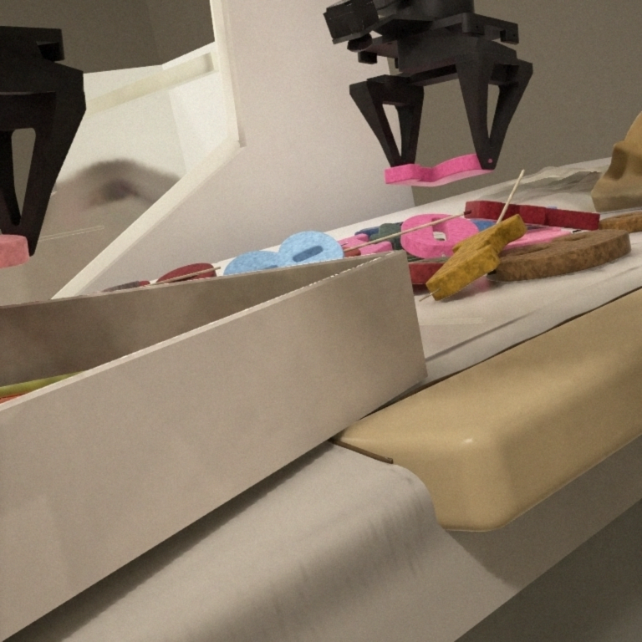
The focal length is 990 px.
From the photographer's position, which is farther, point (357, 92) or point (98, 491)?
point (357, 92)

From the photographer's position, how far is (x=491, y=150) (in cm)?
68.9

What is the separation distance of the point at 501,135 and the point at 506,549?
1.476ft

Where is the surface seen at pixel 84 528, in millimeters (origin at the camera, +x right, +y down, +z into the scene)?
(-51, 45, 213)

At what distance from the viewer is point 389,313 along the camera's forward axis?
0.32m

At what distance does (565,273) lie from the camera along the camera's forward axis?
492 mm

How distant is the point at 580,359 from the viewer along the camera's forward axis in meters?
0.32

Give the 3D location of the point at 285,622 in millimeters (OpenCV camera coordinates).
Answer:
(-9, 72, 238)

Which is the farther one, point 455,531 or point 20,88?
point 20,88

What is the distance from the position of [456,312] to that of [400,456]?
18.6cm

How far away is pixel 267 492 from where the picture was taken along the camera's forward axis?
0.27m

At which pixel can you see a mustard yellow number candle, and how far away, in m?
(455,277), 0.487 m

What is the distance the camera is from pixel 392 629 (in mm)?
263

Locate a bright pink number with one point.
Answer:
(422,179)

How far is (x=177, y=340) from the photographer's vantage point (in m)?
0.24

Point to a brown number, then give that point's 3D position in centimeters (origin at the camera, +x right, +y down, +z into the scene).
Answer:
(575, 259), at (12.6, -3.0, 49.0)

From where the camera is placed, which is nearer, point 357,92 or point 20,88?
point 20,88

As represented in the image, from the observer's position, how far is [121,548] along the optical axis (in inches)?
8.73

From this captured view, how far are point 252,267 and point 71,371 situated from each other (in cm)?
17.7

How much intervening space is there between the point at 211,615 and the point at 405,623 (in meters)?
0.07
